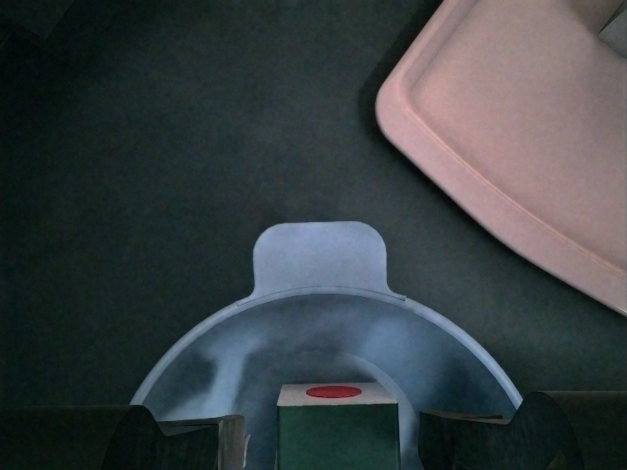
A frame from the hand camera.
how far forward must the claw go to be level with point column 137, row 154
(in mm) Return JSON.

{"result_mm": 41}

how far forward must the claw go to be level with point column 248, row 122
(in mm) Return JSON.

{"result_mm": 41}

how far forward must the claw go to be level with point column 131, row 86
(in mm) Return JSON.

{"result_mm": 41}

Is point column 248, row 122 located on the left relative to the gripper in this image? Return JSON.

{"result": true}

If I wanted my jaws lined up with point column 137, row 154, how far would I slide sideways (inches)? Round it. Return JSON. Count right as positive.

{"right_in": -3}

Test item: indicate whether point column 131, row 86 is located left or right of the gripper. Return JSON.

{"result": "left"}

